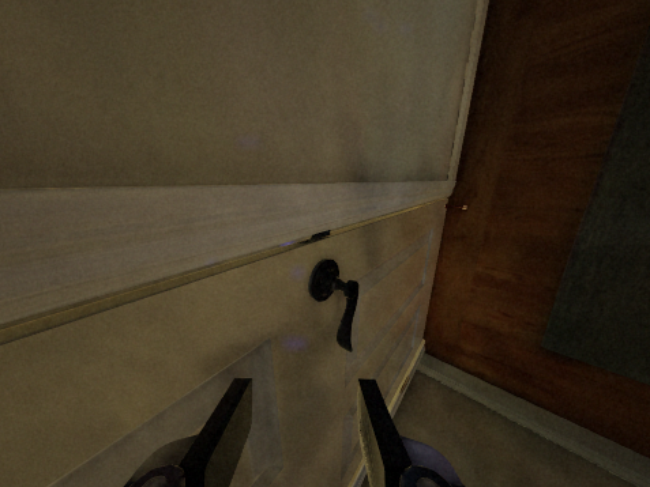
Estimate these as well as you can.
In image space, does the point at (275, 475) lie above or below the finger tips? In the shot, the point at (275, 475) is below the finger tips.
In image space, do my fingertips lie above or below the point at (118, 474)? In the 2D image, the fingertips are above the point at (118, 474).
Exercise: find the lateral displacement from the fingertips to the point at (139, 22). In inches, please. 3.9 inches left.
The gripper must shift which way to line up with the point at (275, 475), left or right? Left, that's it.
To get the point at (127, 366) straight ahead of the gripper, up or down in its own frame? You'd move down.
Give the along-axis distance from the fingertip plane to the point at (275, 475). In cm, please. 23.2 centimeters or so.
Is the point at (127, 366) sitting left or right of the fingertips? Looks like left.
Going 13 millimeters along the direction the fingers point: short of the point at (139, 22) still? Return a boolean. True
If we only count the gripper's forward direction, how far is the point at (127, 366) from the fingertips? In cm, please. It's 5.6 centimeters.
